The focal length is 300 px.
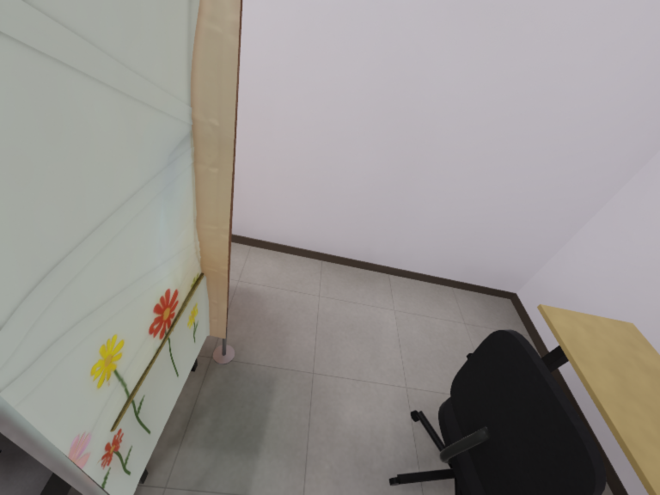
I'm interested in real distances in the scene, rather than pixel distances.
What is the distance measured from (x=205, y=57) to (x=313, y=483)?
1742mm

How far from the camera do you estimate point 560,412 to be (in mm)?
774

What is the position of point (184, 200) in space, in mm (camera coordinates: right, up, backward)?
(-452, 145, -945)

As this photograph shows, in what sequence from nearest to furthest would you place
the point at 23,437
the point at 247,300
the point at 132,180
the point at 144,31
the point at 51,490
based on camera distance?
the point at 23,437
the point at 144,31
the point at 132,180
the point at 51,490
the point at 247,300

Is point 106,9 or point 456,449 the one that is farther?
point 456,449

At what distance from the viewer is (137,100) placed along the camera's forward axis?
61.8cm

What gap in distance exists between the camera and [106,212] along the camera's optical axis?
611 millimetres

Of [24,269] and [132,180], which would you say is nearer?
[24,269]

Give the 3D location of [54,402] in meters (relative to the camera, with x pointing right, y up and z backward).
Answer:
(-0.506, -0.285, -0.561)

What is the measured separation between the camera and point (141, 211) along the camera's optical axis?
73.3cm

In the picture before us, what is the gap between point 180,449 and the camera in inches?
55.61

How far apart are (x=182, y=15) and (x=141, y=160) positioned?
1.078ft

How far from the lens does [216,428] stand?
1.507m

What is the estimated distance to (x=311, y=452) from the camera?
1531mm

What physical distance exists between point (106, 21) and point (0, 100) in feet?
0.711

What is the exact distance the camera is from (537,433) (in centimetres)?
84.7

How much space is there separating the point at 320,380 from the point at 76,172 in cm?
163.5
